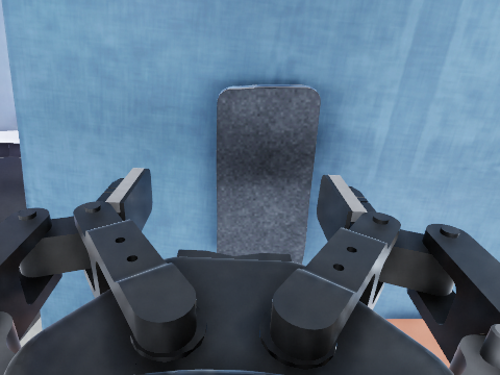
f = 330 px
<question>From the camera, how far is the point at 90,96, in centimeters? Number only.</question>
<answer>20.3</answer>
<question>Fingertips to the dark eraser, what's the distance, in centimeters? Number only.</question>
<answer>3.9</answer>
<question>Is the point at 90,96 sitting left or right of the fingertips?</question>
<answer>left</answer>
<question>What is the forward (approach-axis) distance from the jaw tips to the point at 315,233, in centimeters? Number only.</question>
<answer>5.0</answer>
<question>The point at 433,343 sits on which side of the fingers, left or right?</question>
<answer>right</answer>
<question>How big is the sideways gap from the hand to the point at 315,233, and which way, in centimeters?</question>
<answer>5.4 to the right</answer>
